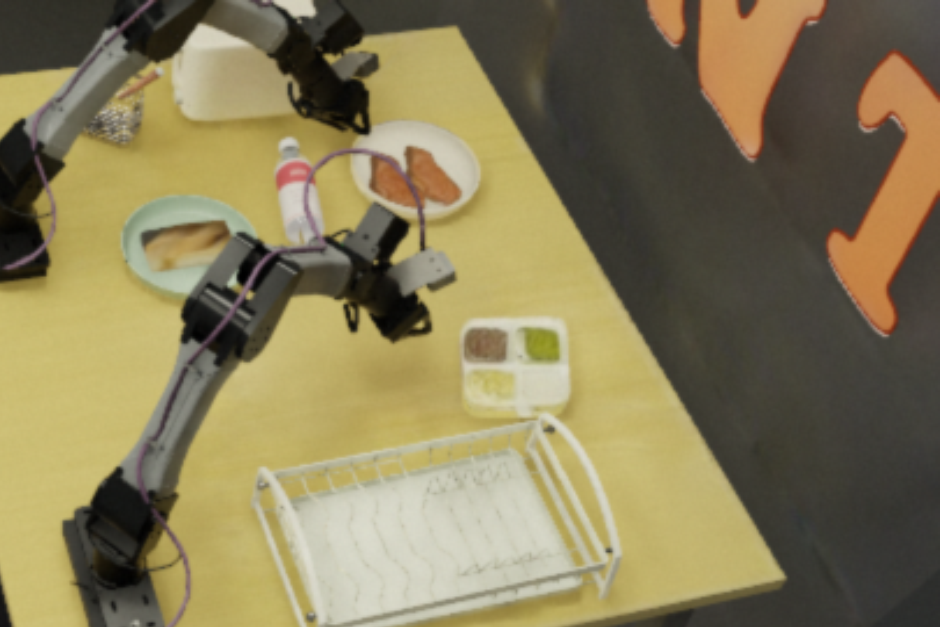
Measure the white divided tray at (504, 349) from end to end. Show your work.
Actual size ≈ 16.2 cm
Endpoints: (459, 369), (568, 365)
Size in the image = √((568 − 459)² + (369 − 365)²) = 109 px
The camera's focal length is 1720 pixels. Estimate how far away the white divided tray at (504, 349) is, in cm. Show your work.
Distance = focal length × actual size ÷ size in the image = 1720 × 16.2 ÷ 109 = 255.6 cm
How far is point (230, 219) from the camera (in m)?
2.61
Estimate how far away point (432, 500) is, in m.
2.31
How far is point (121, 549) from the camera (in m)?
2.06
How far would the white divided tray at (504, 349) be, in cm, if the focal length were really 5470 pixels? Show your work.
Distance = focal length × actual size ÷ size in the image = 5470 × 16.2 ÷ 109 = 813.0 cm
